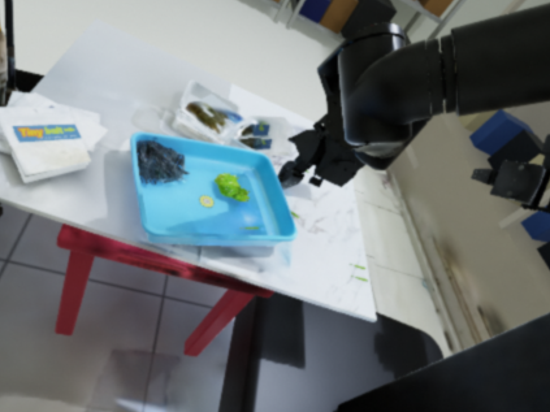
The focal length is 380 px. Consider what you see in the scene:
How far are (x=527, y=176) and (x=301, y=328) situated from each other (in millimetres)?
616

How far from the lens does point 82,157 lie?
2.068 ft

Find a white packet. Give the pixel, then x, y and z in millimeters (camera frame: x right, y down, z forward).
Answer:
[59, 146], at (-362, -100, 622)

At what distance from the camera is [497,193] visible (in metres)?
0.943

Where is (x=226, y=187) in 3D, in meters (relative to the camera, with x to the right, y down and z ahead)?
(-0.098, -0.036, 0.766)

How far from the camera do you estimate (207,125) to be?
82.4 centimetres

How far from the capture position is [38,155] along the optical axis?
59.1 centimetres

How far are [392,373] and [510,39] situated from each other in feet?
2.657

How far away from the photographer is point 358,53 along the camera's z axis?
1.444 ft

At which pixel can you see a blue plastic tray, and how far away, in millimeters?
(181, 203), 707 millimeters

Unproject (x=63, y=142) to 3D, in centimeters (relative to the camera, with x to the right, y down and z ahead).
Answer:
(-36.0, -10.8, 63.1)

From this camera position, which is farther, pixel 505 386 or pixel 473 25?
pixel 505 386

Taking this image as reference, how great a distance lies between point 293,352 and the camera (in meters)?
0.833

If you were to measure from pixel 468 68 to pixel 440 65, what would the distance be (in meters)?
0.024

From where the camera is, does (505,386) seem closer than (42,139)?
Yes

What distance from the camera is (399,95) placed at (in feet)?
1.285

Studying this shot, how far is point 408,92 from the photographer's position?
1.266 ft

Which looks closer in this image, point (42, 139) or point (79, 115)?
point (42, 139)

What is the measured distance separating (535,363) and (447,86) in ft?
1.227
